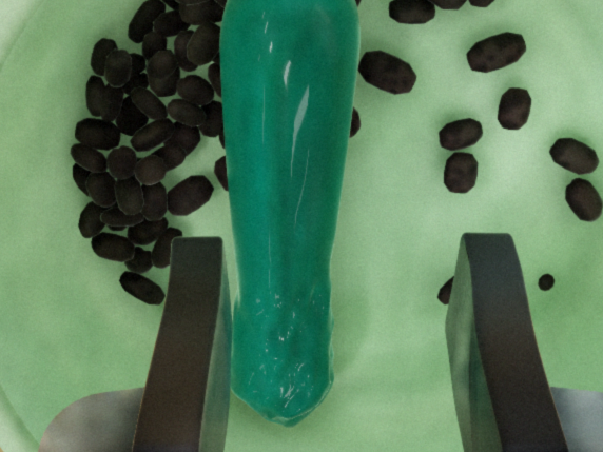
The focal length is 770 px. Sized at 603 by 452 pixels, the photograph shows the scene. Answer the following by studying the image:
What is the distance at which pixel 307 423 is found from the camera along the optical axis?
0.654ft

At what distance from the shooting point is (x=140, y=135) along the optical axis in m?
0.163

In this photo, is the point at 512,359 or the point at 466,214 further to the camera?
the point at 466,214

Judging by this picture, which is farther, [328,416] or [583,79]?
[328,416]

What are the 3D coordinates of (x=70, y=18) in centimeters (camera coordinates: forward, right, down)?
(13.8, -4.1, -3.7)

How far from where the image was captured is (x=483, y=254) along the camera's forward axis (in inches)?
4.20

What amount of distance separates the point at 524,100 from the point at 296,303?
0.066m

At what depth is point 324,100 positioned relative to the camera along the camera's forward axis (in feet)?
0.456

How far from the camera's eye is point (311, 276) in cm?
16.2

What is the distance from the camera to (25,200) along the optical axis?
153mm

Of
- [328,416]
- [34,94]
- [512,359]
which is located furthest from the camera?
[328,416]

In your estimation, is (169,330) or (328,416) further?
(328,416)

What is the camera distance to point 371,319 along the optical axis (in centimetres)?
19.6

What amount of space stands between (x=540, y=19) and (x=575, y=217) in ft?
0.160

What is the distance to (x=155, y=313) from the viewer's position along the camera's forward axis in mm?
191

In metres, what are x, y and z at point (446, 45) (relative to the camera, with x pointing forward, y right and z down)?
(0.167, 0.031, -0.039)

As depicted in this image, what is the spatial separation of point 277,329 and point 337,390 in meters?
0.044

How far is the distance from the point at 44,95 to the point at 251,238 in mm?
48

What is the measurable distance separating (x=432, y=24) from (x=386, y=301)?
0.068 metres

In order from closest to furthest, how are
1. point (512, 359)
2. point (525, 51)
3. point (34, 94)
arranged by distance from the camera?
point (512, 359), point (34, 94), point (525, 51)

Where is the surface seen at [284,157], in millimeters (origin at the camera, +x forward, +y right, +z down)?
(143, -3, -13)

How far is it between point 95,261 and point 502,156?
9.7cm

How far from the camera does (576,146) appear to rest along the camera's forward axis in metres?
0.173
